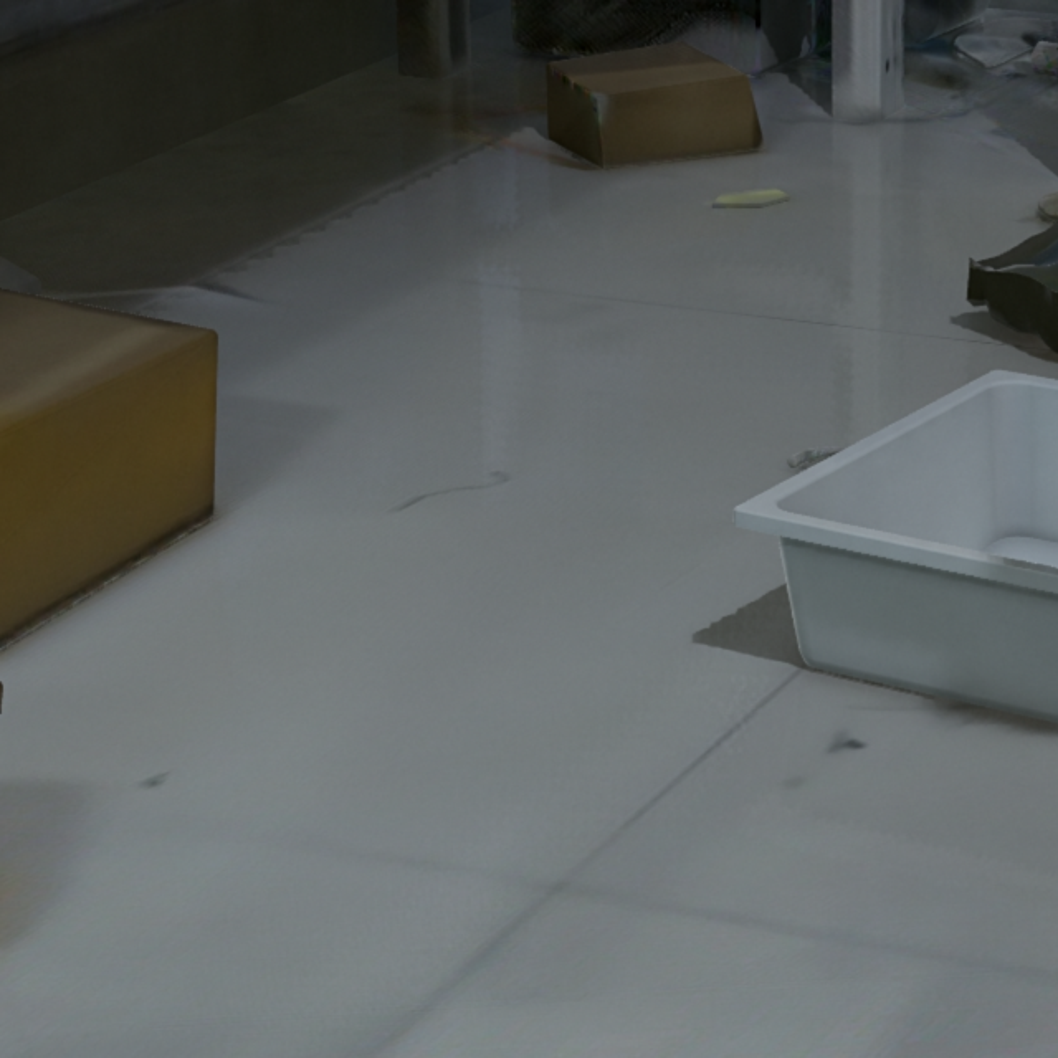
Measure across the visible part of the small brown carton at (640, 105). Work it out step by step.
Physical size ≈ 15.3 cm
Edges: (547, 118), (751, 91)
Size in the image = √((751 - 547)² + (118 - 91)²) = 206 px
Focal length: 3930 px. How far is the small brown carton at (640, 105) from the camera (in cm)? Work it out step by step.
Depth = focal length × physical size / size in the image = 3930 × 15.3 / 206 = 291.9 cm
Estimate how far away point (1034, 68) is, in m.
3.04
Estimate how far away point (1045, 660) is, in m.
1.81
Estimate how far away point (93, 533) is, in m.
1.97
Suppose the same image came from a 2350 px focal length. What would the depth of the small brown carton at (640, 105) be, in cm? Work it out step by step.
Depth = focal length × physical size / size in the image = 2350 × 15.3 / 206 = 174.5 cm
